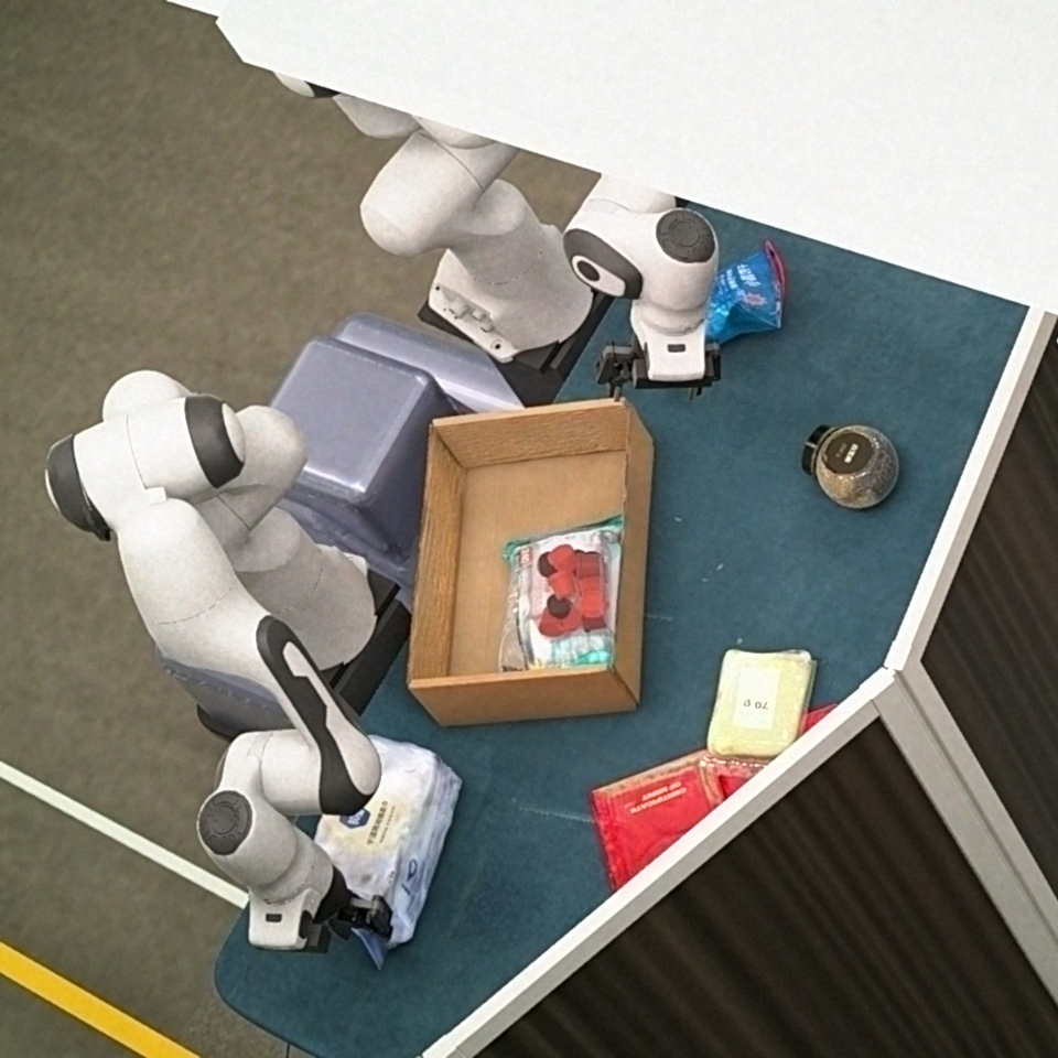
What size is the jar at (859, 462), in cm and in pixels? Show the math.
True size: about 9.8 cm
Edges: (839, 503), (876, 430)
Size in the image = sqrt((876 - 839)^2 + (503 - 430)^2) = 82 px
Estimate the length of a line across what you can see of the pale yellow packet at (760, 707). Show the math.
True size: about 14.6 cm
Edges: (747, 770), (772, 653)
Size in the image = sqrt((772 - 747)^2 + (770 - 653)^2) = 120 px
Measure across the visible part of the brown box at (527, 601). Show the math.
True size: about 39.0 cm
Edges: (521, 719), (539, 406)
Size in the image = sqrt((539 - 521)^2 + (719 - 406)^2) = 314 px
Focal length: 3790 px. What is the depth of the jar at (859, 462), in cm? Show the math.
Distance = focal length * true size / size in the image = 3790 * 9.8 / 82 = 453.0 cm
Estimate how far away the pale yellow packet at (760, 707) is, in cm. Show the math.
Distance = focal length * true size / size in the image = 3790 * 14.6 / 120 = 461.1 cm
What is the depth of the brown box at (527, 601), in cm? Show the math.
Distance = focal length * true size / size in the image = 3790 * 39.0 / 314 = 470.7 cm
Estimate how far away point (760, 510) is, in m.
4.615
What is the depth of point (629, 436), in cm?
458.9
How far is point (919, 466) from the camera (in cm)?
457.7
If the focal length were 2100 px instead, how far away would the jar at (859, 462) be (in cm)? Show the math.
Distance = focal length * true size / size in the image = 2100 * 9.8 / 82 = 251.0 cm
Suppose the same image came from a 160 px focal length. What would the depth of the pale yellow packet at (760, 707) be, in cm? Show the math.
Distance = focal length * true size / size in the image = 160 * 14.6 / 120 = 19.5 cm
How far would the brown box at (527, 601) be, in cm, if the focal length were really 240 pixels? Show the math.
Distance = focal length * true size / size in the image = 240 * 39.0 / 314 = 29.8 cm
